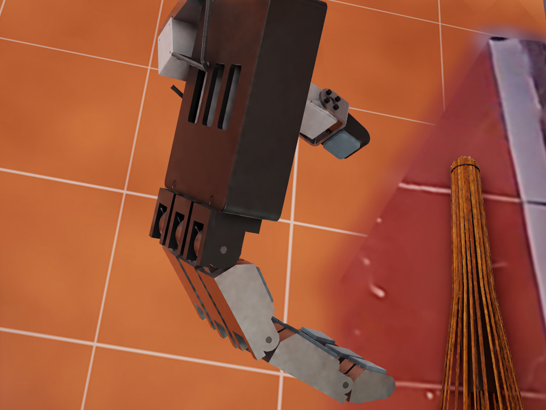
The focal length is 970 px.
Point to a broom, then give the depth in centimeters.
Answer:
(486,312), 163.1 centimeters

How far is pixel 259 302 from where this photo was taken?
0.532m

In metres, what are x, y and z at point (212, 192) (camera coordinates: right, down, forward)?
(-0.033, -0.007, 0.527)

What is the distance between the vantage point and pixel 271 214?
52.1 centimetres

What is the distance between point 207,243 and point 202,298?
69 mm

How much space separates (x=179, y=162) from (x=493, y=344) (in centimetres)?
115.6

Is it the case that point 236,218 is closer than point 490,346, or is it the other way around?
point 236,218

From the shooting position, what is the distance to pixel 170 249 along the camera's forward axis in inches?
23.11

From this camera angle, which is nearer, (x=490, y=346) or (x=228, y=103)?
(x=228, y=103)

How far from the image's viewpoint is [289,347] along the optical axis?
543mm

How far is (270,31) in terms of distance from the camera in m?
0.504

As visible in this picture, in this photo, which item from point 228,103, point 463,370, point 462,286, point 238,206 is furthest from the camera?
point 462,286

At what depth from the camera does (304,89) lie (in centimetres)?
51.7

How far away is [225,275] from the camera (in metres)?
0.521

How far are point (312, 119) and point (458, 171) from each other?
4.024 ft

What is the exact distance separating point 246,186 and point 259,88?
0.168 feet

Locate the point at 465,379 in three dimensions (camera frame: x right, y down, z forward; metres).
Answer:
(0.311, 0.282, 1.569)

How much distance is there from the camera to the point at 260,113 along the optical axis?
0.509m
